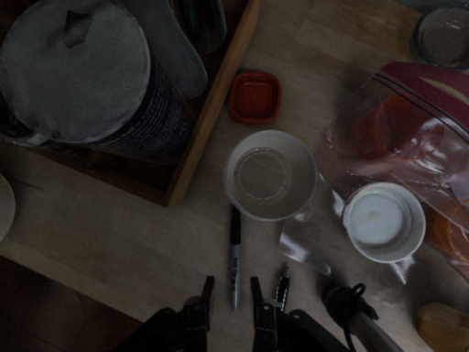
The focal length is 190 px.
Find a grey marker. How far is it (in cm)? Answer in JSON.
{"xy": [236, 275], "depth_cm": 23.4}
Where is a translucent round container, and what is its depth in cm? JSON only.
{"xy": [256, 179], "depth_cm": 24.6}
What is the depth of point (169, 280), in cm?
24.6
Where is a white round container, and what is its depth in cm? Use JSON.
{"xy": [387, 210], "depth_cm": 24.1}
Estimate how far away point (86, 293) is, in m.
0.247
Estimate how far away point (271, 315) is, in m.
0.117
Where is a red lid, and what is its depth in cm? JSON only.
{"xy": [257, 99], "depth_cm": 24.6}
